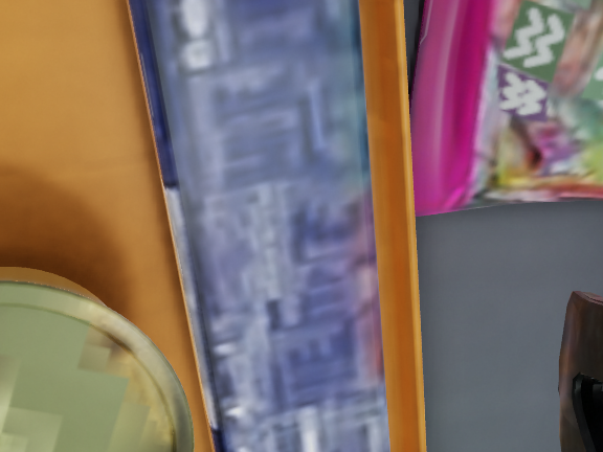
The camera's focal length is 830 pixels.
### Tell me how far it is between pixel (228, 111) and pixel (281, 262). Report lengths in centimetres.
5.7 centimetres.

### Checking: how far is pixel (555, 267) from pixel (600, 78) in centimetres?
9.4 centimetres.

### What depth does the camera see pixel (228, 111) at in centimetres?
26.4 centimetres.

